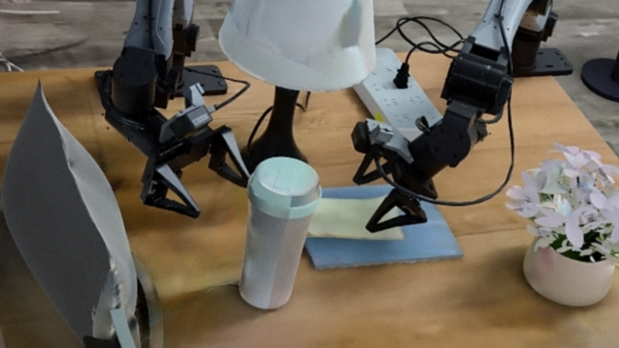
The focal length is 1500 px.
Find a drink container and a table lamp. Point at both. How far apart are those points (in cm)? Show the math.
Drink container: at (270, 272), depth ≈ 190.2 cm
Table lamp: at (292, 38), depth ≈ 199.0 cm
Gap across the image ≈ 30.1 cm
Depth gap = 199.0 - 190.2 = 8.8 cm
Distance = √(gap across the image² + depth gap²) = √(30.1² + 8.8²) = 31.4 cm
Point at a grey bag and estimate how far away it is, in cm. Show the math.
Location: (72, 198)
Opposite edges: (22, 257), (117, 203)
Size in pixels = √((117 - 22)² + (257 - 203)²) = 109 px
True size ≈ 13.4 cm
Depth = focal length × true size / size in pixels = 1500 × 13.4 / 109 = 184.4 cm
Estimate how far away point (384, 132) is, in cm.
199.2
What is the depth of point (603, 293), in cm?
206.3
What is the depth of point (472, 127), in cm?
198.0
